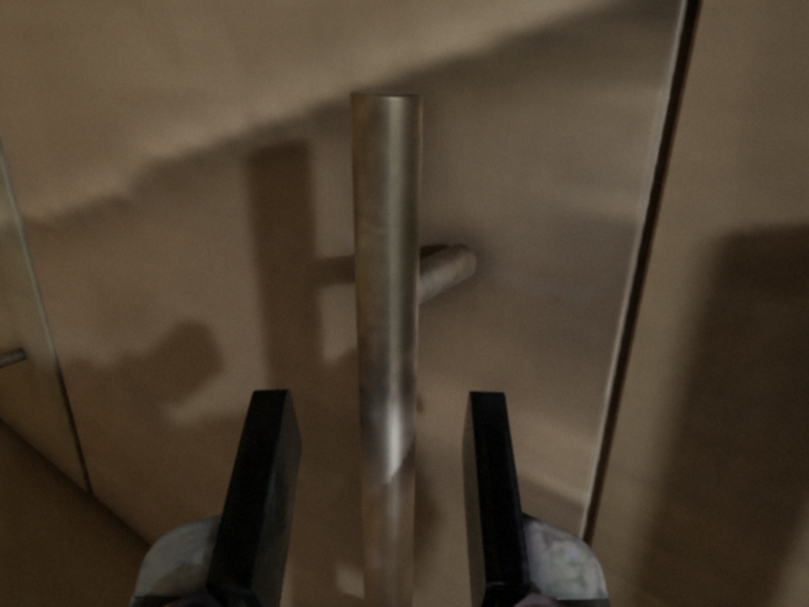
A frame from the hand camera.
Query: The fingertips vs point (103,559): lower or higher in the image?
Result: In the image, the fingertips appear higher than point (103,559).
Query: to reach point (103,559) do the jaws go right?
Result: no
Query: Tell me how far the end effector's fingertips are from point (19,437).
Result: That's about 16 in.
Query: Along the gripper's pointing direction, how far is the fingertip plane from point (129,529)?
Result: 3 in from the fingertips.
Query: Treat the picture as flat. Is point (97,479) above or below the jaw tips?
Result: In the picture, point (97,479) is below the jaw tips.
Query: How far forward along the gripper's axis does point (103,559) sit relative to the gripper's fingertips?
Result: Something like 2 in.
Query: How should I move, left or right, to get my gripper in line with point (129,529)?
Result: Left, no doubt.
